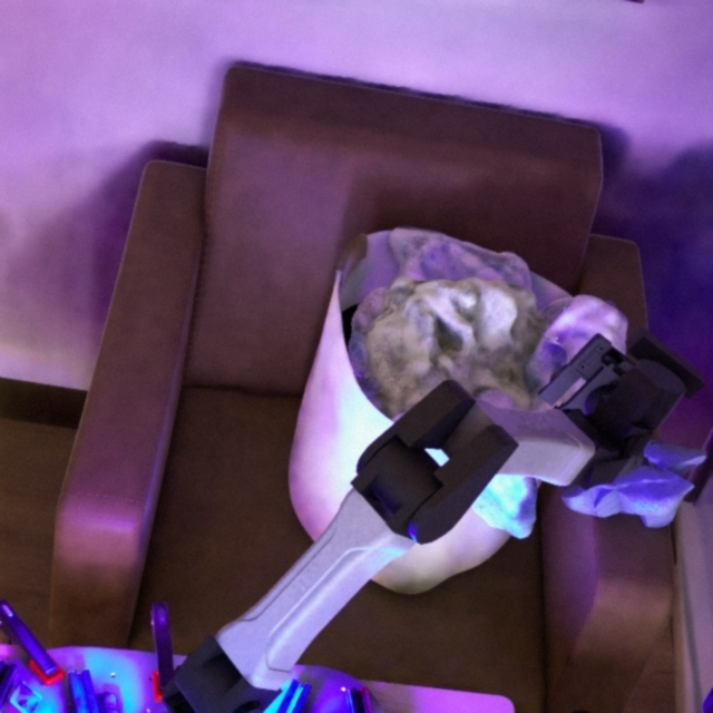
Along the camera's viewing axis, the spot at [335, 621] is 2.06 m out.
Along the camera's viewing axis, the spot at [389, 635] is 2.06 m out.
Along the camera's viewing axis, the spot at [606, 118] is 2.29 m out.
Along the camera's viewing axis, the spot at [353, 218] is 2.21 m out.
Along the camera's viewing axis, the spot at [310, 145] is 2.17 m out.
